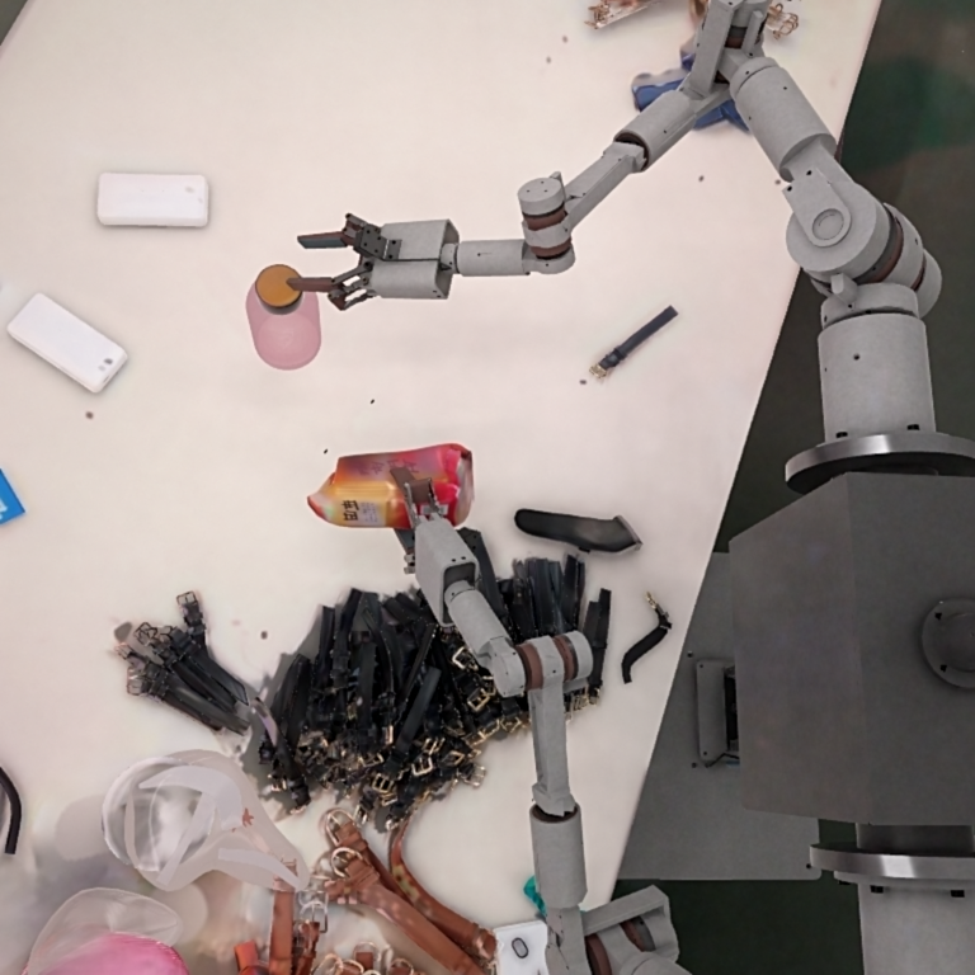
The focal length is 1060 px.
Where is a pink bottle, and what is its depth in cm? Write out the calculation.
Location: (297, 328)
Edges: (250, 325), (321, 325)
Size in the image = 321 - 250 = 71 px
Real size ≈ 9.8 cm
Depth = focal length * real size / size in the image = 1060 * 9.8 / 71 = 146.3 cm
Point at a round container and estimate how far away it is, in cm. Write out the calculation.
Location: (193, 806)
Edges: (216, 869), (218, 751)
Size in the image = sqrt((218 - 216)^2 + (869 - 751)^2) = 118 px
Real size ≈ 14.1 cm
Depth = focal length * real size / size in the image = 1060 * 14.1 / 118 = 126.7 cm
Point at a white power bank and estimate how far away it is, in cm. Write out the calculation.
Location: (95, 370)
Edges: (21, 311), (113, 374)
Size in the image = sqrt((113 - 21)^2 + (374 - 311)^2) = 112 px
Real size ≈ 15.2 cm
Depth = focal length * real size / size in the image = 1060 * 15.2 / 112 = 143.9 cm
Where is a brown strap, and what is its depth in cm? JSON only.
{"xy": [428, 941], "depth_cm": 130.8}
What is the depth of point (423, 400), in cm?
152.5
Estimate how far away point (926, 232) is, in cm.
260.9
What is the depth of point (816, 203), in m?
0.952
